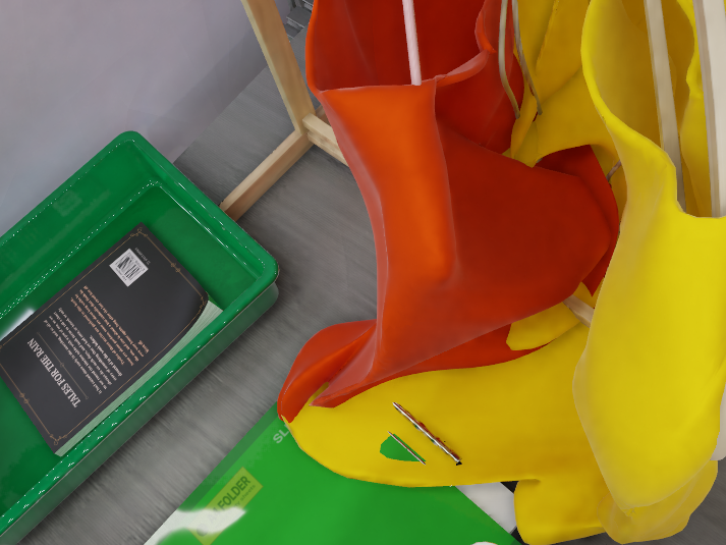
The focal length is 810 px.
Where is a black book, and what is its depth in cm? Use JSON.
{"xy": [69, 385], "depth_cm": 80.0}
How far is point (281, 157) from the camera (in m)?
0.843
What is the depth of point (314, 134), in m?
0.848
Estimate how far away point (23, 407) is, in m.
0.801
